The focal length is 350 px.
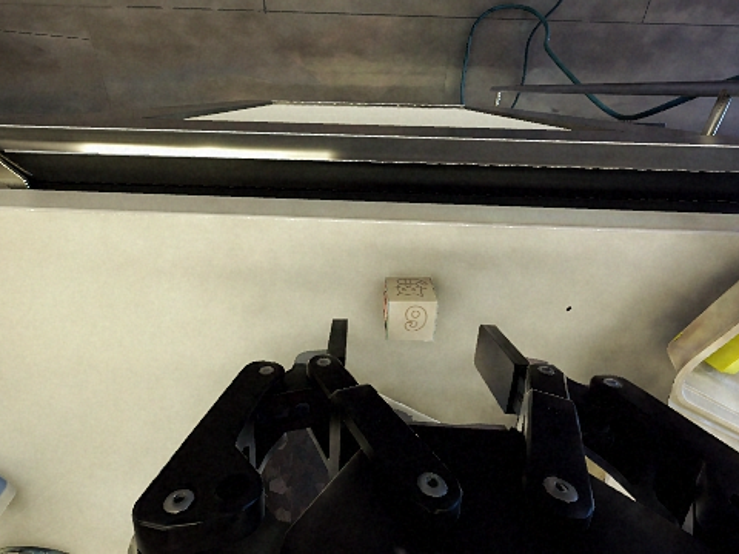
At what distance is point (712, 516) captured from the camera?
0.08 meters

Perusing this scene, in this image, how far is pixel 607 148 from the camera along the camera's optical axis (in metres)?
0.25

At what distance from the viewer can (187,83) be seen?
922 mm

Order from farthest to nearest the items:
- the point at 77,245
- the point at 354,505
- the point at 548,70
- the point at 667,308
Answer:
the point at 548,70, the point at 667,308, the point at 77,245, the point at 354,505

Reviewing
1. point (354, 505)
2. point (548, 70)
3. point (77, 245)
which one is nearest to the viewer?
point (354, 505)

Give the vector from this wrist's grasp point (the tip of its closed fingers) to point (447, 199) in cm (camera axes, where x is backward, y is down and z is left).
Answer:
(-9.5, -8.8, -3.9)

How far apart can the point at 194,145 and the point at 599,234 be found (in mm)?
271

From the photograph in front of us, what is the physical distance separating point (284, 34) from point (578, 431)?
1061 millimetres

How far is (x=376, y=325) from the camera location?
250 mm

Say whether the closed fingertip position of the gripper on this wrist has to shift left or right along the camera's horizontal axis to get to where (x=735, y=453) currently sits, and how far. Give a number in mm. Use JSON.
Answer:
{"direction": "right", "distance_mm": 71}

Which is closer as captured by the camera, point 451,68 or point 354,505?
point 354,505

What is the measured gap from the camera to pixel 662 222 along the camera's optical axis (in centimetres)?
23.4

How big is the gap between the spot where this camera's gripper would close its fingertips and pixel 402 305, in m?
0.04

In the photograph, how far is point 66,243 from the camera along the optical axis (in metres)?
0.21

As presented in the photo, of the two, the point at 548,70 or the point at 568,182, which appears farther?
the point at 548,70

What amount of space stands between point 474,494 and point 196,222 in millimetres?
203

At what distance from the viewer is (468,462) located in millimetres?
85

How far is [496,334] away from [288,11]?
1012mm

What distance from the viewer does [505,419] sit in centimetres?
29.8

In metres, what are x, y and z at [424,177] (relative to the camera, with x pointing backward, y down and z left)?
(-0.259, -0.073, -0.039)

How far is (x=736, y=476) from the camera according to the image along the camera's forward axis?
3.31 inches

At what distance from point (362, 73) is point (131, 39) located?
1.975ft

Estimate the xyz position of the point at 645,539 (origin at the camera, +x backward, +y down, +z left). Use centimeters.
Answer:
(-7.0, 5.0, -5.3)

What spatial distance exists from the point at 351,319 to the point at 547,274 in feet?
0.43

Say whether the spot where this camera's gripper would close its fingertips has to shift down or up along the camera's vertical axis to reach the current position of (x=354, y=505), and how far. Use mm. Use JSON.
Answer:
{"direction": "down", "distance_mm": 17}

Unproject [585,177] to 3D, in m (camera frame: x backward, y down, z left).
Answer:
(-0.263, -0.072, -0.155)

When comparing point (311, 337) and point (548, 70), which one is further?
point (548, 70)
